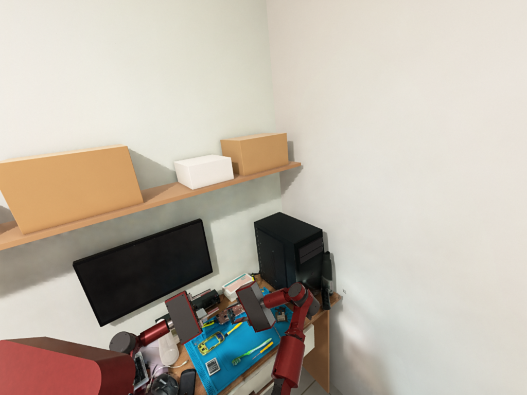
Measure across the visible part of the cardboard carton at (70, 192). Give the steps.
Real size: about 20.1 cm
Edge pixels: (60, 151), (78, 220)
Apparent size = sqrt((78 - 60)^2 + (220 - 151)^2) = 71 px
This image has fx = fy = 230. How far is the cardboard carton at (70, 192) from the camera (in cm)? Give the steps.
Distance = focal length * real size / apparent size = 230 * 20.1 / 71 = 65.1 cm
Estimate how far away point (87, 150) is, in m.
0.662
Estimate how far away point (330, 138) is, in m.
1.000
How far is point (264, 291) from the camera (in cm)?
122.6
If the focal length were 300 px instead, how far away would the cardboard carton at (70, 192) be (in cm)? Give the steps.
Distance = focal length * real size / apparent size = 300 * 20.1 / 71 = 84.9 cm
